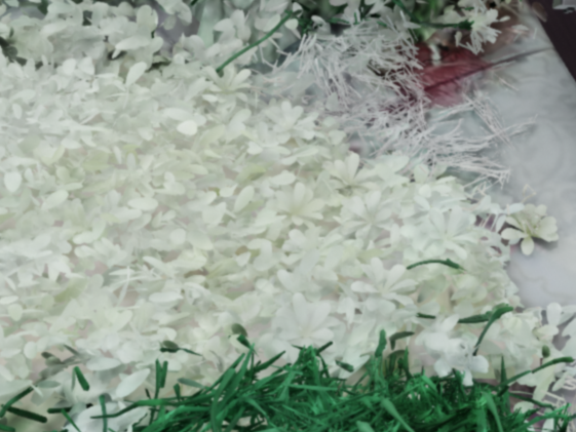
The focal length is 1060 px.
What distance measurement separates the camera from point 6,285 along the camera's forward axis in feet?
1.800

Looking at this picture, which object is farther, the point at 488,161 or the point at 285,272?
the point at 488,161

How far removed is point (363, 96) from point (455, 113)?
0.060m

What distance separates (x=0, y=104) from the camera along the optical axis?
624 mm

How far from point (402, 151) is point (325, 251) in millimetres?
126

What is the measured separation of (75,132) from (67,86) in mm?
64

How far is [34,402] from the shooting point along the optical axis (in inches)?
19.71

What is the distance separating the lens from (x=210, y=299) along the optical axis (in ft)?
1.752

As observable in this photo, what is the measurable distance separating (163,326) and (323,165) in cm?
15.7

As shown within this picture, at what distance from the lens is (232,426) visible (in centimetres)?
43.5

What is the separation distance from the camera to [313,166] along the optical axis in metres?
0.624

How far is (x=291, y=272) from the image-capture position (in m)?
0.558

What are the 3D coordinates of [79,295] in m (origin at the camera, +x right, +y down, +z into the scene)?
(-0.104, 0.039, 0.529)

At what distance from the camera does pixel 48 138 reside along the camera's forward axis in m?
0.605

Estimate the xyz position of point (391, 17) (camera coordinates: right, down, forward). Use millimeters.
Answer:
(68, -130, 697)

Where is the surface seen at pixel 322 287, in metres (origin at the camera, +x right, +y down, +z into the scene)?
(0.018, 0.036, 0.540)

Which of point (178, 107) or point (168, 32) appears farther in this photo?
point (168, 32)

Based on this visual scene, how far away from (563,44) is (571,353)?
61.6cm

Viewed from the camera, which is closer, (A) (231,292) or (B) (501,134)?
(A) (231,292)

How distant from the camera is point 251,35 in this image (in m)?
0.714

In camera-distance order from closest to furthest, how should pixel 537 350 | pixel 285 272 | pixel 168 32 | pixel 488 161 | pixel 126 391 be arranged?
pixel 126 391
pixel 285 272
pixel 537 350
pixel 488 161
pixel 168 32

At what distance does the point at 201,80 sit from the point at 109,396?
237 millimetres

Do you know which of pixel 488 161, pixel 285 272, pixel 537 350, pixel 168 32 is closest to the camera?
pixel 285 272
